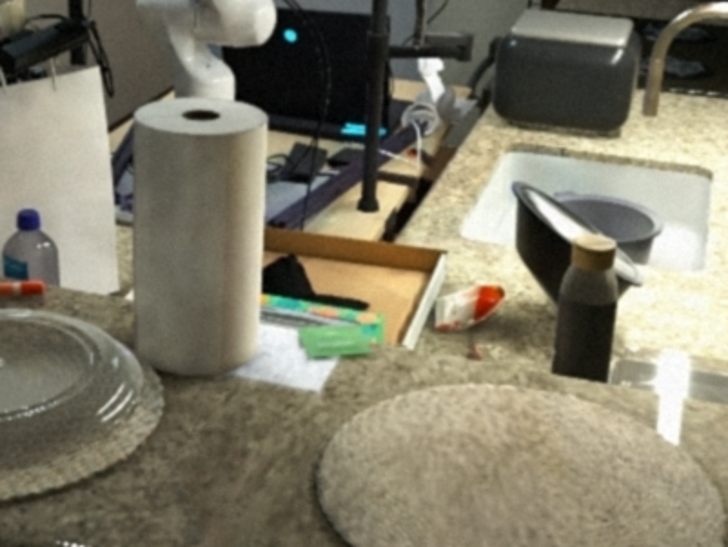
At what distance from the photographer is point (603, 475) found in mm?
1267

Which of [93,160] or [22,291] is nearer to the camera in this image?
[22,291]

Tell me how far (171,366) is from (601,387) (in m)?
0.483

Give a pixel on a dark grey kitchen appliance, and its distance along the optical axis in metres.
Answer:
[600,84], 2.598 metres

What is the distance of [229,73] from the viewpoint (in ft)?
7.518

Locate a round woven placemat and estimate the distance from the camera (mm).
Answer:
[563,478], 1257 mm

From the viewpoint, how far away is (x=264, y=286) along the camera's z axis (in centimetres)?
181.6

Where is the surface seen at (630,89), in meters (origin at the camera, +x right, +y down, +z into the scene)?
(0.548, -0.378, 2.619)

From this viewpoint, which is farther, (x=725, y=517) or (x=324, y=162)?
(x=324, y=162)

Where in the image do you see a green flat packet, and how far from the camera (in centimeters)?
[313, 346], 148.7 centimeters

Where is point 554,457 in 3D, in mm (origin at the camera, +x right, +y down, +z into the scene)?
(192, 184, 1292)

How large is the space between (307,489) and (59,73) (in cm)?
80.9

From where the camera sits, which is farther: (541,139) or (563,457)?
(541,139)

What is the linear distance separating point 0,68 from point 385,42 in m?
0.852

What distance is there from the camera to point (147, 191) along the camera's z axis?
52.65 inches

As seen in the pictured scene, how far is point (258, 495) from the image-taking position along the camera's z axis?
121.1cm

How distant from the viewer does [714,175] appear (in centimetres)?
248.6

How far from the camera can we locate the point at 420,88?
10.714 feet

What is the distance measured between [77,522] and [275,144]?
1.709 metres

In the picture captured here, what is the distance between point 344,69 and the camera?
9.045 ft

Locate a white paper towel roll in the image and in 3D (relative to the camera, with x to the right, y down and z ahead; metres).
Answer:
[177, 324], at (-0.205, 0.056, 1.382)
